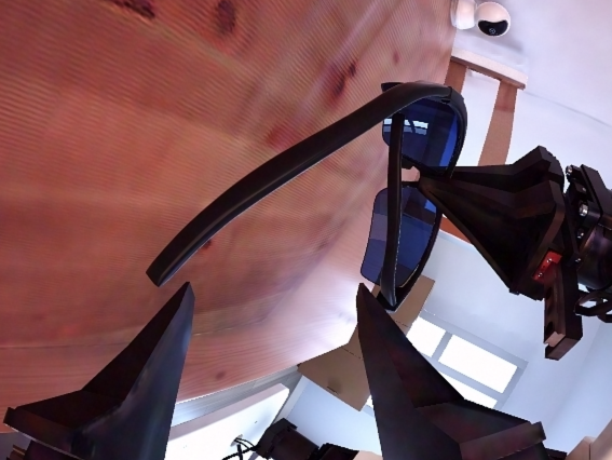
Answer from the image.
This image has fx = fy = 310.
Query: Taking depth into account, what's the distance between the spot at x=287, y=231 and the sunglasses at pixel x=440, y=123? Use cm. Tell me briefly.
Result: Around 17 cm, point to point.
Query: Taking depth into account, what's the distance between the chair at pixel x=500, y=117 and the spot at x=202, y=166? Use cm. Tell me briefly.
Result: Around 67 cm, point to point.
Query: Taking depth into account, what's the distance between the spot at x=357, y=242 and the spot at x=466, y=15? Use cm. Tell me briefly.
Result: Around 48 cm, point to point.
Query: Taking depth into account, what's the distance between the spot at x=431, y=200 and the spot at x=565, y=59? Use cm. Tell me briefly.
Result: Around 66 cm, point to point.
Query: What depth would a depth sensor at the camera report for the chair at pixel x=500, y=117? Use cm. Tell me briefly.
Result: Approximately 57 cm.
Query: Looking at this photo, is the spot at x=466, y=15 farther from the camera than the sunglasses at pixel x=440, y=123?
Result: Yes
Query: Tell me by how much the spot at x=357, y=242 is farther from the camera than the spot at x=7, y=39. Use cm. Tell me briefly.
Result: By about 41 cm.
Query: Can you tell me which is farther away, the spot at x=431, y=200 or the spot at x=565, y=59? Answer in a sentence.
Result: That would be the spot at x=565, y=59.
